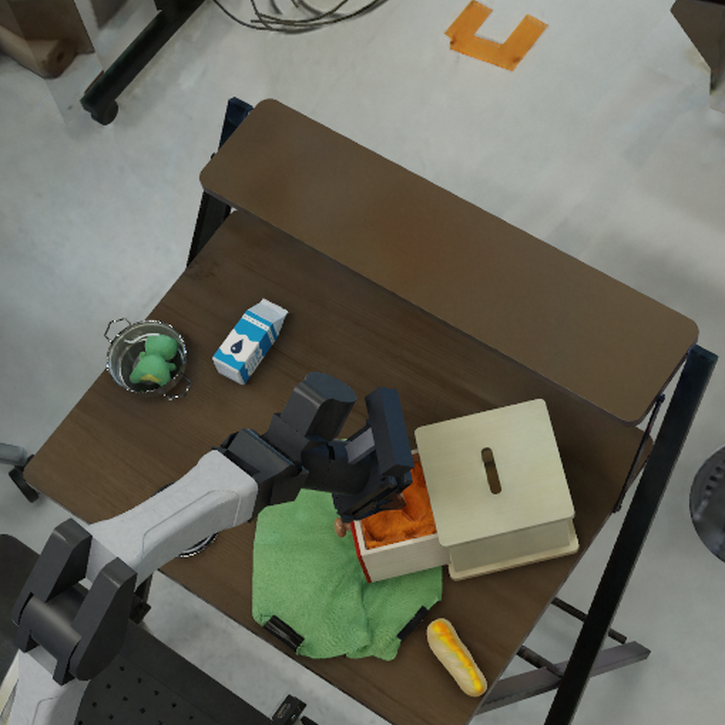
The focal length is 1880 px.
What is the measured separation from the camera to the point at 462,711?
2080 mm

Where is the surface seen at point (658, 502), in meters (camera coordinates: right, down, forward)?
(0.348, 0.164, 2.203)

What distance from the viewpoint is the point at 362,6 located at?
341.5 cm

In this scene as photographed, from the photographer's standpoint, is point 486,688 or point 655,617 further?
point 655,617

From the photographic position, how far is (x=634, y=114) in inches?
127.10

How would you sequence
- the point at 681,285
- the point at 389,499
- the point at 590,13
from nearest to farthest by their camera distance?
the point at 389,499 < the point at 681,285 < the point at 590,13

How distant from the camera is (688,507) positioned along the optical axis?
2899 millimetres

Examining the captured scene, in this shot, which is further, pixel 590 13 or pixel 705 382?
pixel 590 13

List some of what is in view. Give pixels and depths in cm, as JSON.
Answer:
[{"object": "wooden box", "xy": [486, 486], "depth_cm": 207.8}, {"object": "green plush toy", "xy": [144, 372], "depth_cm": 229.7}, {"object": "bread roll", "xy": [452, 653], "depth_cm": 208.8}]

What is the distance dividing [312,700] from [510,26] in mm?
1263

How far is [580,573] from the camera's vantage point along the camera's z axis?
9.442 feet

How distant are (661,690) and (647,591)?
15.4 cm

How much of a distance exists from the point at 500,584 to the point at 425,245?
40.5cm

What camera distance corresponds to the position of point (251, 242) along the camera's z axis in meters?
2.39

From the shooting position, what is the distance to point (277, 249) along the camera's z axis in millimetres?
2384

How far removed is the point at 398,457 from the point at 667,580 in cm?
105.3

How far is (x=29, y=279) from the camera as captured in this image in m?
3.26

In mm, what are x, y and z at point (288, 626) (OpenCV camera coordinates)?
(-84, 301, 2148)
